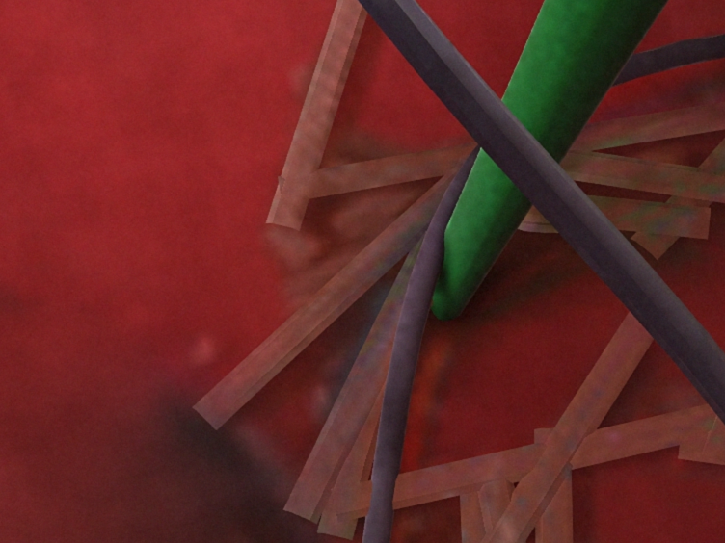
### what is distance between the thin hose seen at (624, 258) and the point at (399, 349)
around 0.307 m

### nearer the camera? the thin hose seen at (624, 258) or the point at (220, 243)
the thin hose seen at (624, 258)

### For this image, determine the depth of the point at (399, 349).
around 0.641 m

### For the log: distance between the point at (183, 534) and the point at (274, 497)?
around 0.030 m

